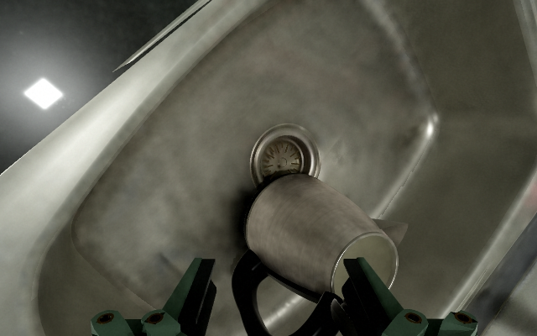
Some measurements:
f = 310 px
**Question:** Before grasping the spot at pixel (x=374, y=31), does the gripper need to go left?
**Answer:** No

**Question:** In the left-right direction, how far is the spot at pixel (x=170, y=175) from the fingers?
**Answer:** For the spot at pixel (x=170, y=175): 13 cm to the left.

**Question:** From fingertips to the spot at pixel (x=347, y=220), what's the distance?
**Answer:** It measures 16 cm.

**Question:** Compute the distance along the gripper's forward axis from the finger tips to the spot at pixel (x=374, y=31).
**Answer:** 35 cm from the fingertips.

**Question:** How far in front of the end effector tip, along its axis, is the spot at pixel (x=170, y=175)?
**Answer:** Approx. 22 cm.

